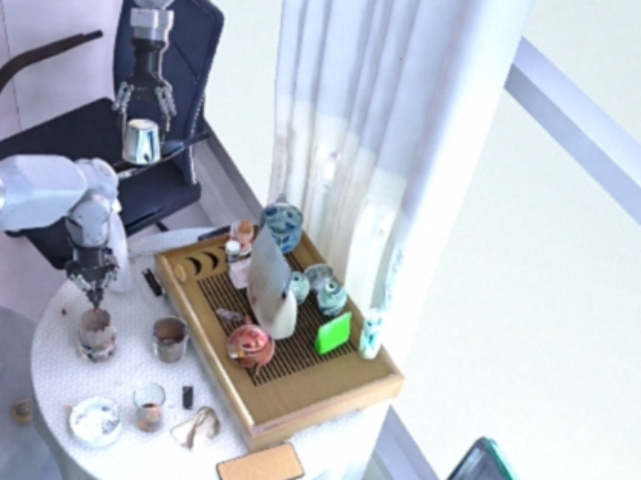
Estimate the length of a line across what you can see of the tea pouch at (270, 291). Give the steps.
True span ≈ 21.8 cm
Endpoints: (263, 227), (276, 338)
Apparent span = sqrt((276 - 263)^2 + (338 - 227)^2) = 112 px
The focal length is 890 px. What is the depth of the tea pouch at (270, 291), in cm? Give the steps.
Distance from the camera = focal length * true span / apparent span = 890 * 21.8 / 112 = 173.2 cm
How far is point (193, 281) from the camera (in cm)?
180.9
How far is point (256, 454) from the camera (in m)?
1.621
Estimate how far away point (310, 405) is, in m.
1.632
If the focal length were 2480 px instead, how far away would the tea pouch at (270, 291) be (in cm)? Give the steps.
Distance from the camera = focal length * true span / apparent span = 2480 * 21.8 / 112 = 482.7 cm
